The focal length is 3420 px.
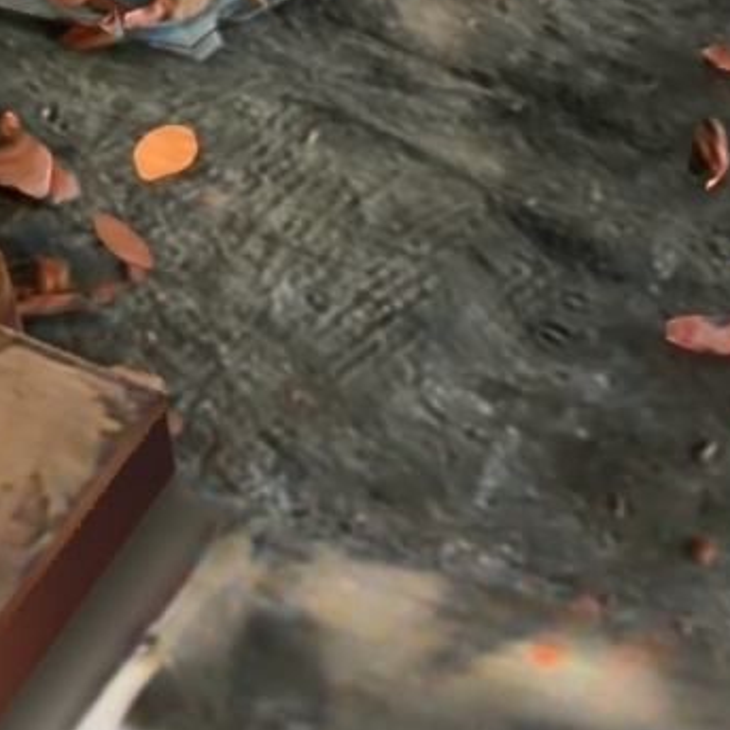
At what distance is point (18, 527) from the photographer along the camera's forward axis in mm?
878

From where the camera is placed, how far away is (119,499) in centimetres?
90.4

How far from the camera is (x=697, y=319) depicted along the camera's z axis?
94.9 centimetres

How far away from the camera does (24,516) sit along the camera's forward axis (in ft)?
2.89

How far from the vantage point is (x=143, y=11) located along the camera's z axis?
1039 mm

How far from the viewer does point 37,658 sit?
89.1cm

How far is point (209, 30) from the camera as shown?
3.400 ft

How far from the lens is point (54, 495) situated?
2.900 feet

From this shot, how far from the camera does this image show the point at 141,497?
91.6 cm
